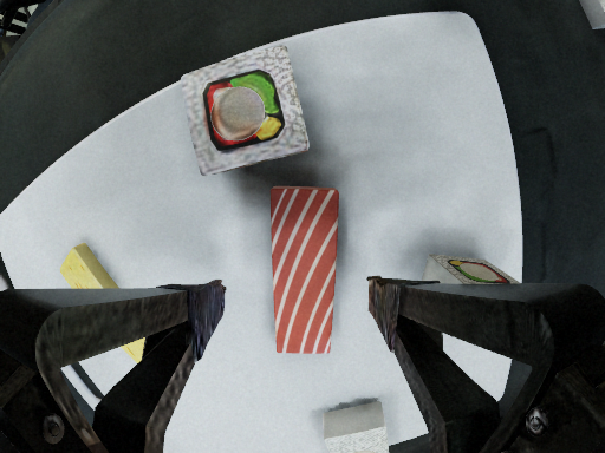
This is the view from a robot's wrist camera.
Would the hand remain short of the point at (64, 51) following a 5 cm forward move along its axis? True or false?
Answer:
False.
What's the sideways correction so the jaws line up with the point at (594, 207)? Answer in centimeters.
Answer:
22 cm right.
Teleop question: on the wrist feed, do I drive up or down to aim at the point at (64, 51)?
Answer:
Up.
fingertips to the point at (195, 264), full move in tool frame pls
Answer in centimeters.
Answer:
5 cm left, 0 cm up and 2 cm forward.
The point at (64, 51), left or right of the fingertips, and how much? Answer in centimeters.
Answer:
14 cm left.
What depth does the camera see the point at (594, 207) at? Answer in centimeters.
Answer:
About 11 cm.
In the end effector frame, what up/down move lines me up with the point at (594, 207)? Answer in centimeters.
Answer:
3 cm up.
